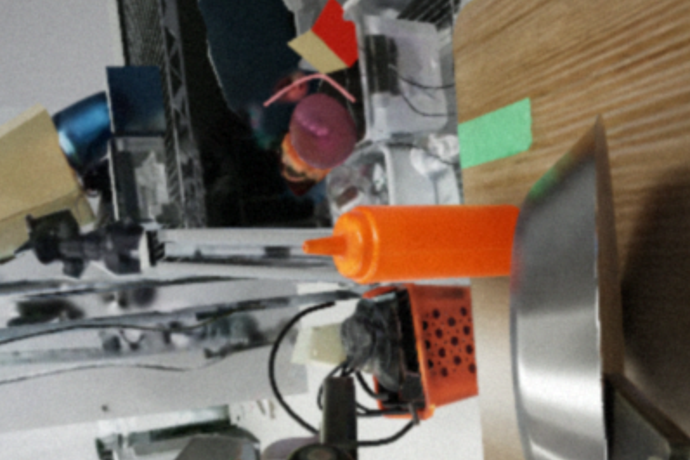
- the orange sauce bottle left/right of gripper: left
- TCP approach offset of the orange sauce bottle: 5 inches
